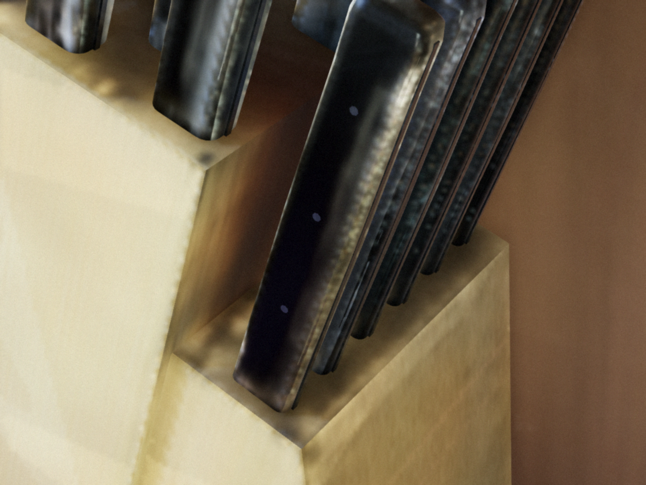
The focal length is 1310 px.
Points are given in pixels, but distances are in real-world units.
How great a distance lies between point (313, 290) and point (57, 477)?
122 mm

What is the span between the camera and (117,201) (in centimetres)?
28.2

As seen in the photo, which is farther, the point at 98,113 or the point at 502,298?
the point at 502,298

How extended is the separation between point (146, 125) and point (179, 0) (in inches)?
1.14

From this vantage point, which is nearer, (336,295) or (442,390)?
(336,295)

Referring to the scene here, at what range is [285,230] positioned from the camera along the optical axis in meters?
0.267

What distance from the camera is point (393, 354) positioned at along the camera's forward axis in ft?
1.055

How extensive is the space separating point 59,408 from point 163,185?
0.307 ft

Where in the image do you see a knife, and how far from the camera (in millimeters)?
(201, 106), 262 millimeters

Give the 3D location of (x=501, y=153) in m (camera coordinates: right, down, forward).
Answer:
(0.045, -0.023, 0.331)

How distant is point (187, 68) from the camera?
0.259m

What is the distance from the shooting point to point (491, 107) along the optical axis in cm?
28.9

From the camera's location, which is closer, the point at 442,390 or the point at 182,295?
the point at 182,295

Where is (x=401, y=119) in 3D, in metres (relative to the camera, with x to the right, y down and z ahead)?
(0.014, -0.022, 0.240)

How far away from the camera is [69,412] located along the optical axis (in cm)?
33.6

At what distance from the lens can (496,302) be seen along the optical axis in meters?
0.364

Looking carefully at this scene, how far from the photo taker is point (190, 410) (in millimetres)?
311

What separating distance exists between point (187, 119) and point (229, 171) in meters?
0.014
